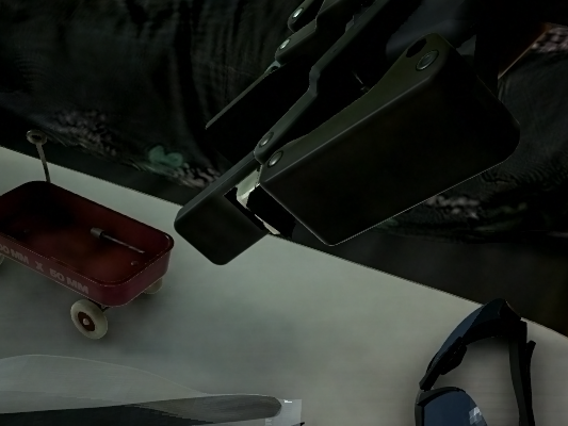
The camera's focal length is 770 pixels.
Looking through the camera, the red toy at (18, 218) is about 41.9 cm away.
From where the picture was taken, the black sunglasses at (431, 405) is about 33.2 cm away.
Between the spot at pixel (230, 371) and the spot at pixel (167, 65), the one closer to the camera is the spot at pixel (230, 371).
As for the spot at pixel (404, 10) and the spot at pixel (407, 425), the farther away is the spot at pixel (407, 425).
The red toy at (18, 218) and the black sunglasses at (431, 405) sit about 24.0 cm from each other.
Out of the spot at pixel (308, 100) and the spot at pixel (214, 133), the one further from the camera is the spot at pixel (214, 133).
